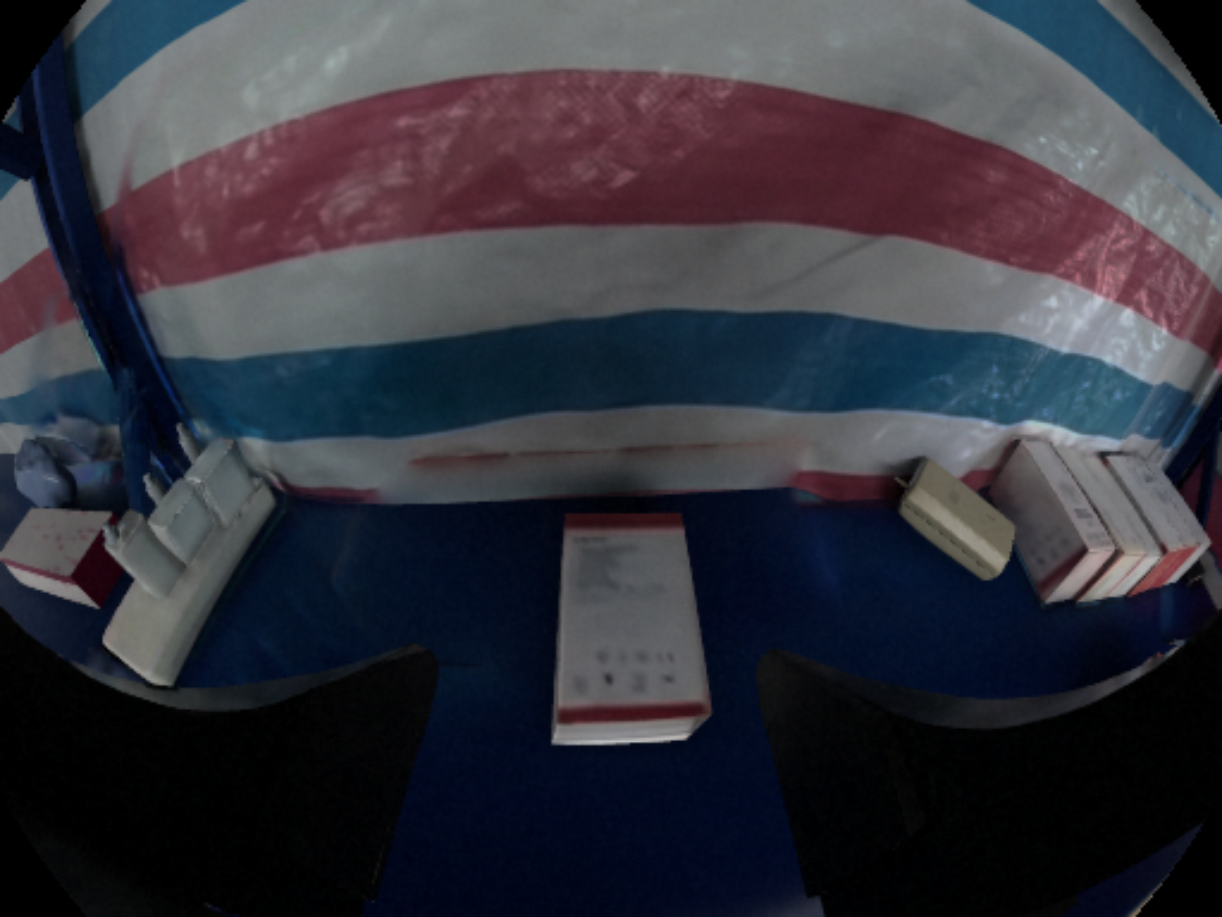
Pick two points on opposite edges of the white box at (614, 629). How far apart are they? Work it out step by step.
Real span: about 7.0 cm
Opposite edges: (558, 629), (699, 629)
Span in the image = 699 - 558 = 141 px
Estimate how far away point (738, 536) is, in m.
0.33
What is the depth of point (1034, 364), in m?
0.27
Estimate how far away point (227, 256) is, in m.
0.19
